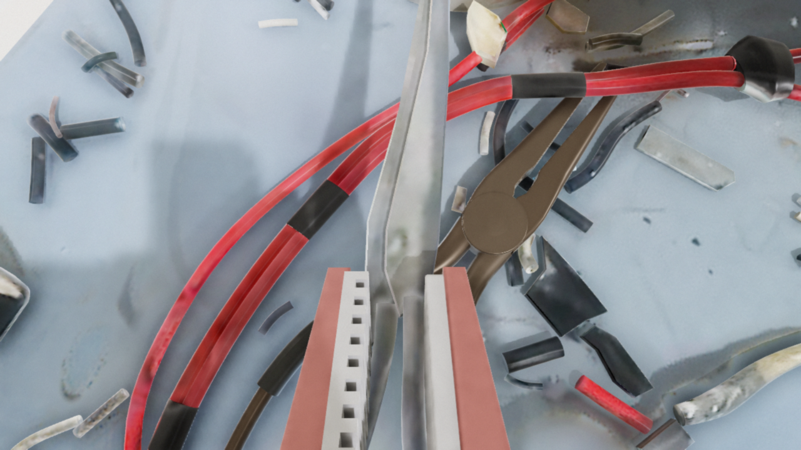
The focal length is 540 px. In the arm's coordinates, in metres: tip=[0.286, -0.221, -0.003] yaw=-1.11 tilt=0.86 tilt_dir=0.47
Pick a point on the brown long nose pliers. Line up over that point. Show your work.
Brown long nose pliers: at (489, 212)
Where the gripper would land: (397, 312)
Offset right in the picture ≈ 0.024 m
Offset up in the picture ≈ 0.030 m
Picture right, in the arm's axes = (cos(yaw), sin(yaw)) = (cos(-1.11), sin(-1.11)) = (0.445, -0.896)
Picture up, in the arm's axes = (-sin(yaw), cos(yaw)) = (0.896, 0.445)
Move = offset right · picture right + offset up · picture up = 0.024 · (0.445, -0.896) + 0.030 · (0.896, 0.445) = (0.038, -0.008) m
Goal = tip + move = (0.286, -0.221) + (0.038, -0.008) = (0.324, -0.229) m
Distance to move = √(0.038² + (-0.008)²) = 0.039 m
Lined up already (within 0.02 m)? 0.039 ≥ 0.02, so no
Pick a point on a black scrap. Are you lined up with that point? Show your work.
Black scrap: at (557, 287)
Where the gripper would land: (397, 312)
Offset right in the picture ≈ 0.045 m
Offset up in the picture ≈ 0.011 m
Picture right, in the arm's axes = (cos(yaw), sin(yaw)) = (cos(-1.11), sin(-1.11)) = (0.445, -0.896)
Picture up, in the arm's axes = (-sin(yaw), cos(yaw)) = (0.896, 0.445)
Move = offset right · picture right + offset up · picture up = 0.045 · (0.445, -0.896) + 0.011 · (0.896, 0.445) = (0.030, -0.035) m
Goal = tip + move = (0.286, -0.221) + (0.030, -0.035) = (0.316, -0.256) m
Distance to move = √(0.030² + (-0.035)²) = 0.046 m
Lined up (within 0.02 m)? 0.046 ≥ 0.02, so no
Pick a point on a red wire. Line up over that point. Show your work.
Red wire: at (196, 277)
Where the gripper would land: (397, 312)
Offset right in the picture ≈ -0.057 m
Offset up in the picture ≈ 0.014 m
Picture right, in the arm's axes = (cos(yaw), sin(yaw)) = (cos(-1.11), sin(-1.11)) = (0.445, -0.896)
Picture up, in the arm's axes = (-sin(yaw), cos(yaw)) = (0.896, 0.445)
Move = offset right · picture right + offset up · picture up = -0.057 · (0.445, -0.896) + 0.014 · (0.896, 0.445) = (-0.013, 0.057) m
Goal = tip + move = (0.286, -0.221) + (-0.013, 0.057) = (0.273, -0.164) m
Distance to move = √((-0.013)² + 0.057²) = 0.058 m
Lined up already (within 0.02 m)? 0.058 ≥ 0.02, so no
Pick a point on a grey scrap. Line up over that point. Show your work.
Grey scrap: at (719, 178)
Where the gripper would land: (397, 312)
Offset right in the picture ≈ 0.094 m
Offset up in the picture ≈ 0.044 m
Picture right, in the arm's axes = (cos(yaw), sin(yaw)) = (cos(-1.11), sin(-1.11)) = (0.445, -0.896)
Picture up, in the arm's axes = (-sin(yaw), cos(yaw)) = (0.896, 0.445)
Move = offset right · picture right + offset up · picture up = 0.094 · (0.445, -0.896) + 0.044 · (0.896, 0.445) = (0.081, -0.065) m
Goal = tip + move = (0.286, -0.221) + (0.081, -0.065) = (0.367, -0.286) m
Distance to move = √(0.081² + (-0.065)²) = 0.104 m
Lined up already (within 0.02 m)? 0.104 ≥ 0.02, so no
